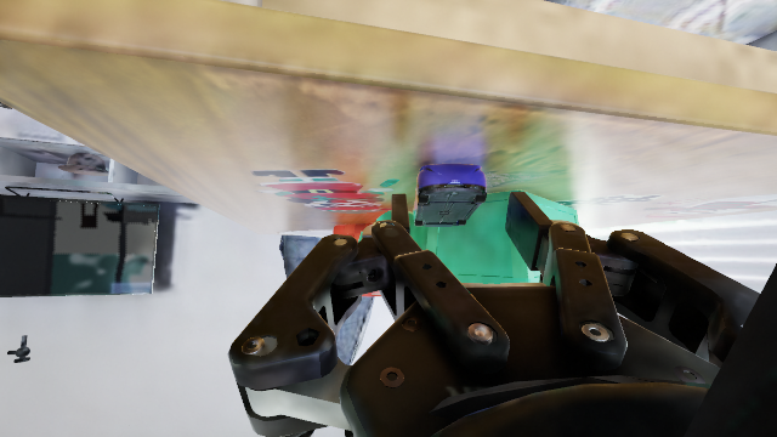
After going 1 inch forward, am I still short of the surface at [771, 83]? True or false? True
What left-right shift would put the TCP in line with the surface at [413, 231]? Use inches. Left by 0.6 inches
Shift needed to aim at the surface at [771, 83], excluding any forward motion? Use inches. Right by 7.2 inches, up by 2.2 inches
fingertips—the surface at [617, 44] distance? Use inches. Around 4.5 inches
Compute the distance along the gripper's forward axis from the finger tips to the surface at [413, 231]. Use inches. Around 3.2 inches
In the camera on the hand, the surface at [413, 231] is how much up or down from the gripper center line? Use inches. Down by 2.3 inches
